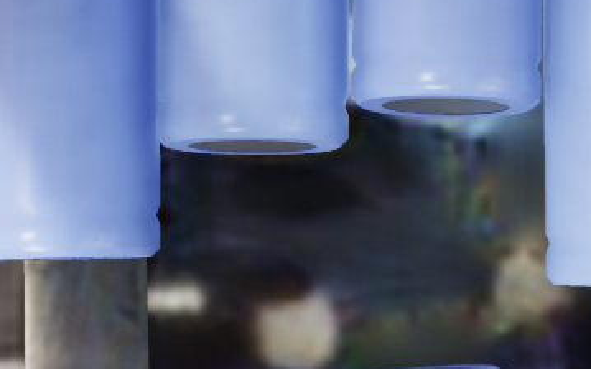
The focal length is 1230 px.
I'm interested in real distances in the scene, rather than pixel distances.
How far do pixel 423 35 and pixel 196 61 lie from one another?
0.021 meters

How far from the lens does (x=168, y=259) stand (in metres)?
0.128

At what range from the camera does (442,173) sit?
0.419 ft

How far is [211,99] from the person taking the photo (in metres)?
0.111

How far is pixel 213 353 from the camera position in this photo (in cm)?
12.7

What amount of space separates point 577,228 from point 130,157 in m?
0.042

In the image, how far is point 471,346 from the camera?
12.6 cm

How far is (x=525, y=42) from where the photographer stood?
11.3 cm

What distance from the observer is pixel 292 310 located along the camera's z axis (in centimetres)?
12.7

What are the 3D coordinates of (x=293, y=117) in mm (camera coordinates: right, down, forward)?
(0, -6, 111)

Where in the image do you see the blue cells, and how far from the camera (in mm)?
(223, 43), 111 mm

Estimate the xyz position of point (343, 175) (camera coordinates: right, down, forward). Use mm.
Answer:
(5, -1, 128)

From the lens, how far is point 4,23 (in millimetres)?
112

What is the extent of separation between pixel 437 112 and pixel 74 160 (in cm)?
3.8
